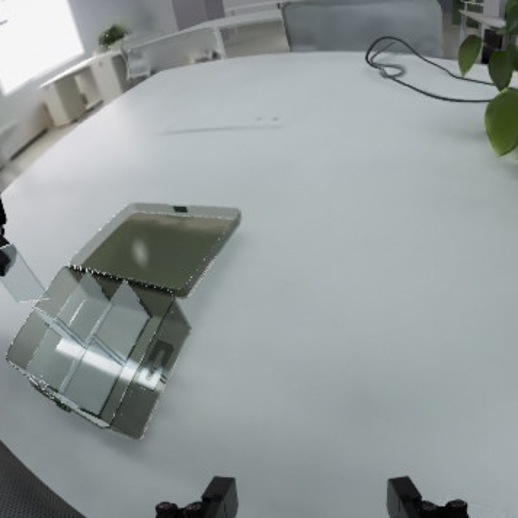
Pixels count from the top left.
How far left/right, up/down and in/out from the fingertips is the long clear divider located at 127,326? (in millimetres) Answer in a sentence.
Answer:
From the current fingertip position, the long clear divider located at 127,326 is reached by moving 156mm to the left, 58mm up and 132mm forward.
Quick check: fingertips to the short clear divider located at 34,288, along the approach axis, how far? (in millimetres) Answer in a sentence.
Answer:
The short clear divider located at 34,288 lies ahead of the gripper tips, along the gripper axis, by 53mm.
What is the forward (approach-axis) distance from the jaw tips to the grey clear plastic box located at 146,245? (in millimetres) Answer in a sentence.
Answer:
The fingertips would come level with the grey clear plastic box located at 146,245 after a forward move of 184mm.
